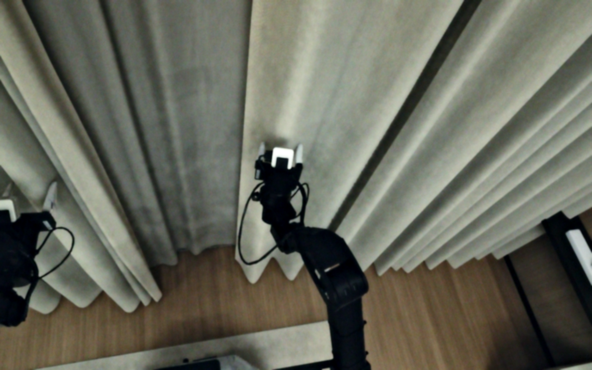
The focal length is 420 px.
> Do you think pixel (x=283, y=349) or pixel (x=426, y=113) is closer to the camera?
pixel (x=426, y=113)
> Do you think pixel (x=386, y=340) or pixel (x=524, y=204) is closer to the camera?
pixel (x=524, y=204)
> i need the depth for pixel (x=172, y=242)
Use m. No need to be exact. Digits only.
1.8
